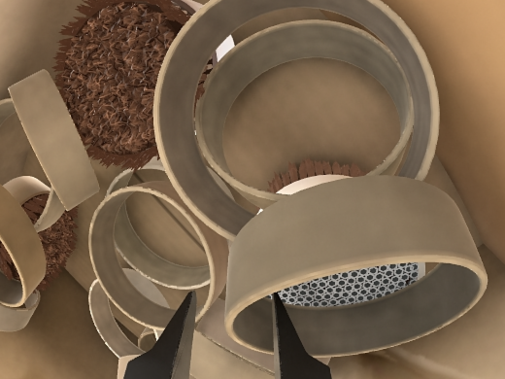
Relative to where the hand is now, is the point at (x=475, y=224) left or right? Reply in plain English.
It's right for the point at (x=475, y=224).
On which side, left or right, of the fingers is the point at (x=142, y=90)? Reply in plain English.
Looks like left.
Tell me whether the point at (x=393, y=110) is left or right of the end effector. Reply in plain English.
The answer is right.
